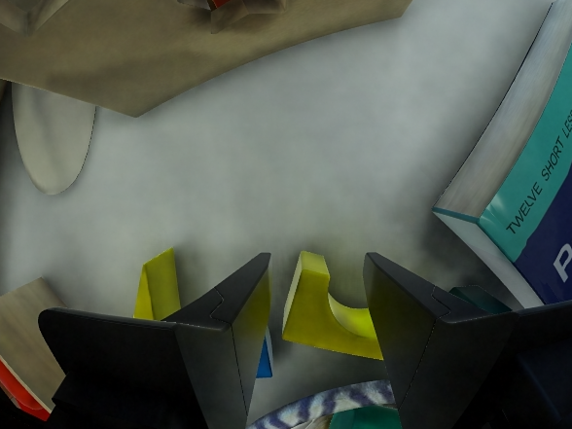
Prompt: Compute the x-y correction (end-effector frame, no approach) needed to point the gripper at pixel (521, 63).
A. 11.6 cm to the left, 9.6 cm up B. 11.6 cm to the left, 9.6 cm down C. 11.6 cm to the right, 9.6 cm down D. 11.6 cm to the right, 9.6 cm up
Response: D.

Prompt: How should I move, left or right, to get my gripper in line with pixel (184, 256)?
A. right B. left
Response: B.

Prompt: Determine if the end effector, advanced 3.3 cm along its pointing direction, would still be short of pixel (521, 63).
A. Yes B. No
Response: A.

Prompt: How far do you have to raise or lower the gripper, in its own frame, to point straight at pixel (147, 75)?
A. 7.2 cm up B. 7.2 cm down
Response: A.

Prompt: Please say if pixel (147, 75) is on the left or right of the tool.
A. left B. right
Response: A.

Prompt: Give me the range from the camera to pixel (184, 256).
A. 13.5 cm B. 19.9 cm
Response: A.

